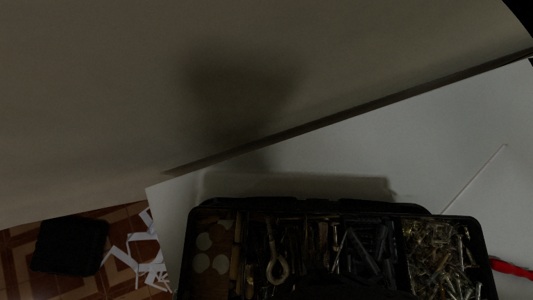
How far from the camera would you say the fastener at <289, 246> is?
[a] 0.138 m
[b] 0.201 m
b
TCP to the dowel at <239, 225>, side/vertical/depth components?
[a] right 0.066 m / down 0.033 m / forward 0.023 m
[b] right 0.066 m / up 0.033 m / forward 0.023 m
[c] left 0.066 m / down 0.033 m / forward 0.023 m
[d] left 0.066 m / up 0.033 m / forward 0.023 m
d
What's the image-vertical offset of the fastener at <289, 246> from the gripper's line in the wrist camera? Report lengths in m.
up 0.013 m
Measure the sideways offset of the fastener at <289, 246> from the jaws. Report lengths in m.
left 0.016 m
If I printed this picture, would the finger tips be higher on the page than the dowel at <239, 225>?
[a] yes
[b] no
b
